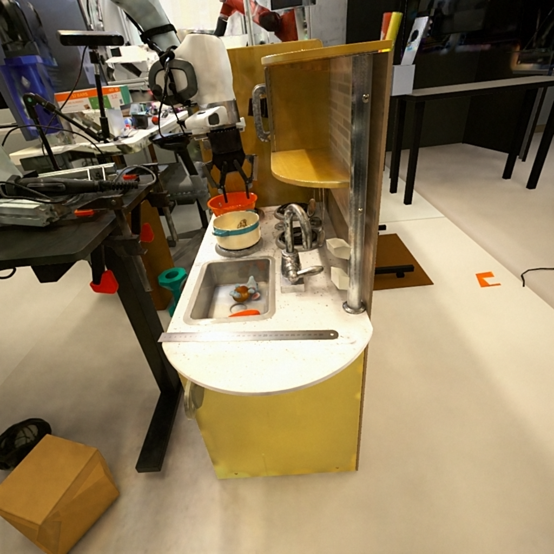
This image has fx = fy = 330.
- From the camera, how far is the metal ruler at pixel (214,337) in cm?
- approximately 60.5 centimeters
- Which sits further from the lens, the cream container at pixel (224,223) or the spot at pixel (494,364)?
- the spot at pixel (494,364)
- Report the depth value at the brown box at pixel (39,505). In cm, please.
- approximately 75.7 centimeters
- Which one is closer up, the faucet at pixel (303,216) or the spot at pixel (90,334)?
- the faucet at pixel (303,216)
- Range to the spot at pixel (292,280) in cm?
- approximately 67.1 centimeters
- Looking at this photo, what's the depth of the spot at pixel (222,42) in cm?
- approximately 68.6 centimeters
